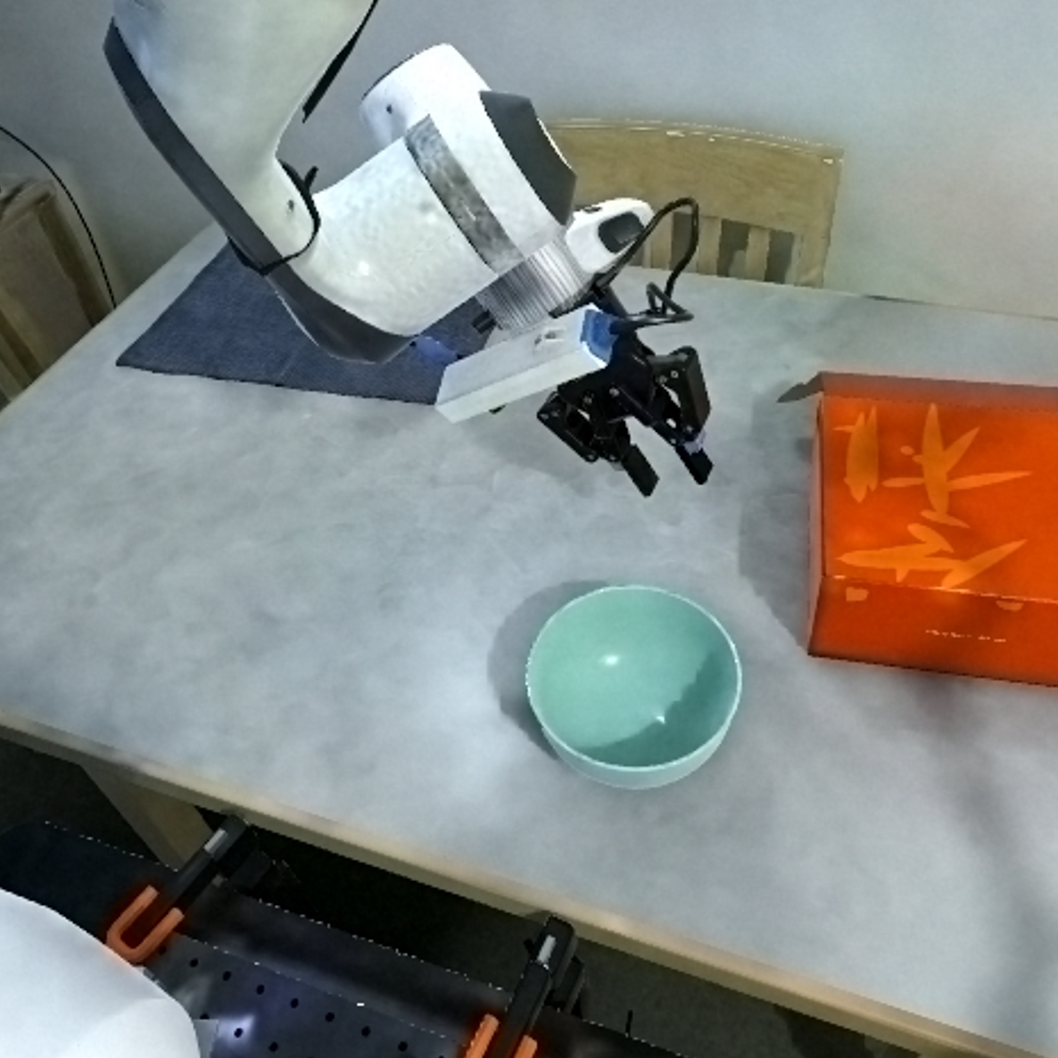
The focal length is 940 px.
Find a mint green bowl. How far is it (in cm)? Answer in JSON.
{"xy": [624, 647], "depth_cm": 73.1}
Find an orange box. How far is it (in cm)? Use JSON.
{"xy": [1018, 569], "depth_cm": 65.7}
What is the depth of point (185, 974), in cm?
59.9
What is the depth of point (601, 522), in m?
0.86
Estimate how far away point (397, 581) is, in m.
0.82
